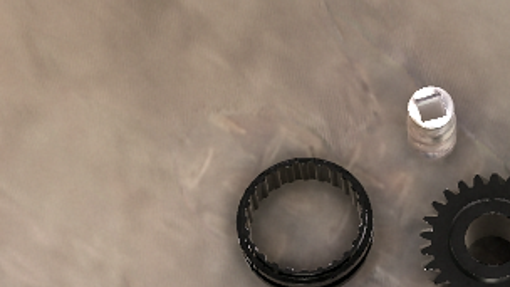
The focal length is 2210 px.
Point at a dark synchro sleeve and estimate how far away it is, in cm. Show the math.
Pixel: (281, 279)
Opposite edges: (236, 226), (374, 226)
Size in pixels = 374 - 236 = 138 px
Actual size ≈ 6.6 cm
Depth = focal length · actual size / size in pixels = 2210 · 6.6 / 138 = 105.7 cm
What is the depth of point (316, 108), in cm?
110.6
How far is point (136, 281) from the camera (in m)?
1.077
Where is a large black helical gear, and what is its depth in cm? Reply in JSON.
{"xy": [463, 276], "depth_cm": 104.6}
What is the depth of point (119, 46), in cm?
111.8
